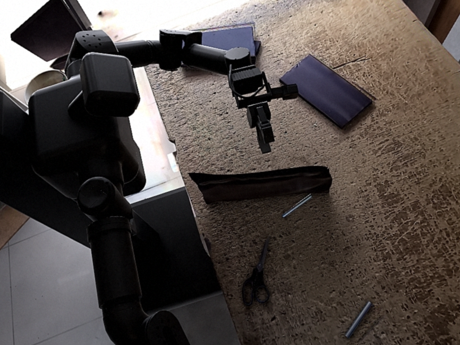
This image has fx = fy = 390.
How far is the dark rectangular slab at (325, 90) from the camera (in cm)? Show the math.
Actual size ≈ 31.8 cm
Endpoints: (294, 66), (358, 115)
Size in pixels = √((358 - 294)² + (115 - 66)²) = 81 px
Depth = focal length × actual size / size in pixels = 390 × 31.8 / 81 = 153.1 cm
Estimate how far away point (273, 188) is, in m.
1.267
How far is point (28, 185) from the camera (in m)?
1.014
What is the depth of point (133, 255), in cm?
81.1
